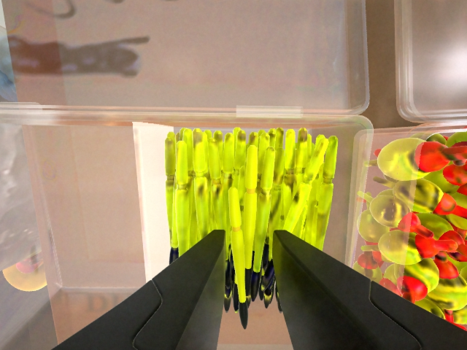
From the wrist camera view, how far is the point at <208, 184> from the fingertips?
2.5 centimeters
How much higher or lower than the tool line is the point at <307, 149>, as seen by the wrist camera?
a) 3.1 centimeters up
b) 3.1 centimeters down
a
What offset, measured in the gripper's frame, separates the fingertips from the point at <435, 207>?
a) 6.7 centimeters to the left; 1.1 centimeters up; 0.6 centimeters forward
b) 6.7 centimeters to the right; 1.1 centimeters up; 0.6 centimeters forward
b
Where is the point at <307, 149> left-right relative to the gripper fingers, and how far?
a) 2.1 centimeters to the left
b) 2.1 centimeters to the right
b
